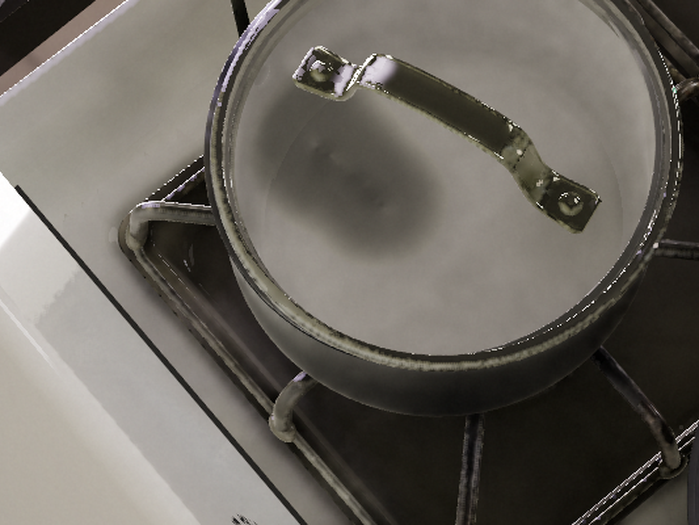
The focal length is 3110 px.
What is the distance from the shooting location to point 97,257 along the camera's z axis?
4.078 feet

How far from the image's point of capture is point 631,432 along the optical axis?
122.7 centimetres

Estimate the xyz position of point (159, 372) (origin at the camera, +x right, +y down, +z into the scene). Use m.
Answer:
(-0.065, 0.037, 1.063)

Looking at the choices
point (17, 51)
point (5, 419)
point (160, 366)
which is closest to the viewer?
point (5, 419)

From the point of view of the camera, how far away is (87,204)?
1251 mm

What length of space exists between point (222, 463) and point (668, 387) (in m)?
0.264

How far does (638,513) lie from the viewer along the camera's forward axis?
1193 millimetres

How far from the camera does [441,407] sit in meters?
1.140

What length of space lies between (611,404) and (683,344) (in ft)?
0.125

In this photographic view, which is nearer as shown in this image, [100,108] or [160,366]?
[160,366]

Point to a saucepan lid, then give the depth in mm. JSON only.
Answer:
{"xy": [411, 192], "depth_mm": 1099}

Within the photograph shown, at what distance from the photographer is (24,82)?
126.1cm

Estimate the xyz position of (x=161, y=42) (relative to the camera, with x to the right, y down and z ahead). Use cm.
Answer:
(-7.6, -8.9, 126.2)

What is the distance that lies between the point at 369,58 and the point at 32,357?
0.210m

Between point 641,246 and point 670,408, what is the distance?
6.10 inches

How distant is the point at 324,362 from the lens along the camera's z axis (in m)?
1.129

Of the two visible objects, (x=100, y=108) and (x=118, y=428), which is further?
(x=100, y=108)

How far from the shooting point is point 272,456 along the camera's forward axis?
1210 millimetres
